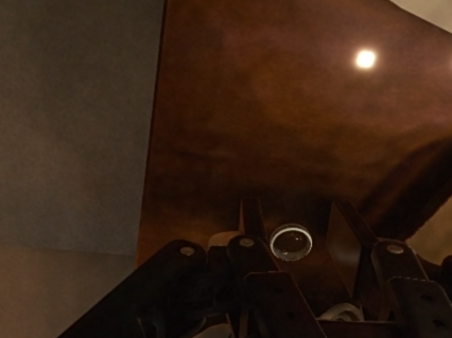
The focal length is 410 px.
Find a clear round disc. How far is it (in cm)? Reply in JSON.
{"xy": [289, 245], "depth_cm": 17.3}
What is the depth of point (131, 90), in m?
0.94
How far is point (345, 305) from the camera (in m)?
0.17
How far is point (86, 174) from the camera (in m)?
1.05
